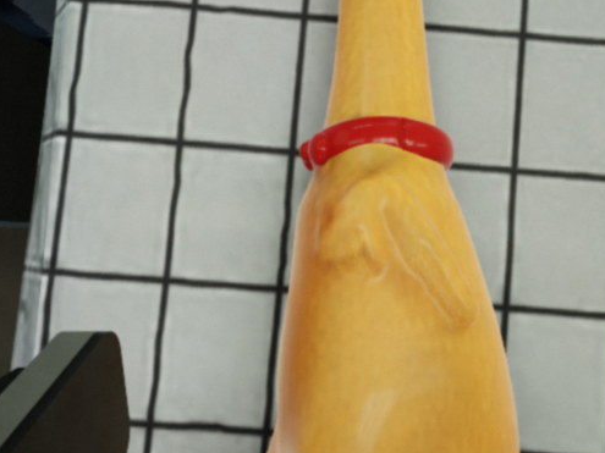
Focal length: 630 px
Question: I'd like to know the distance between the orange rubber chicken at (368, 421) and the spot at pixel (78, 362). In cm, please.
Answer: 7.0

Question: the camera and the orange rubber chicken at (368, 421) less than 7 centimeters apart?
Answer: no

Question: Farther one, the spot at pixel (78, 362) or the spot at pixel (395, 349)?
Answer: spot at pixel (395, 349)

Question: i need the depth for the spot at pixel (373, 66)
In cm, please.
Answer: 16.9

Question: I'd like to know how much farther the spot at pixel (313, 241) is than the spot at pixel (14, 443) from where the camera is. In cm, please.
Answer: 8.9

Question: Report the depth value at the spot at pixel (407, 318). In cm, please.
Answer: 14.2

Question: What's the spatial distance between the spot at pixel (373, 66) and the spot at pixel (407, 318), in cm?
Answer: 7.0

